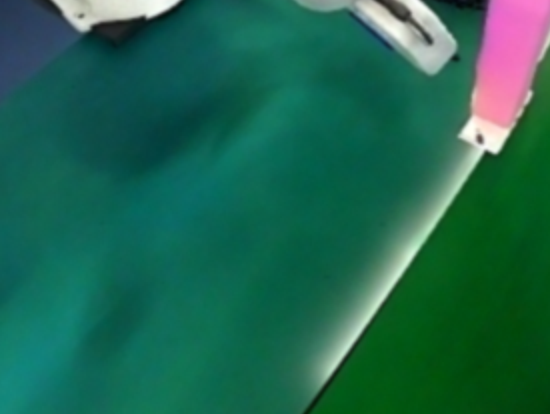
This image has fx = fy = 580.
Euclidean the surface at (273, 277)–the surface at (263, 31) = 30.0 centimetres
the surface at (273, 277) depth = 44.9 centimetres
depth to the surface at (173, 377) = 41.0 centimetres
3D dist the surface at (173, 377) to the surface at (493, 49) = 36.3 centimetres
z offset the surface at (263, 31) from the surface at (177, 323) = 18.5 centimetres
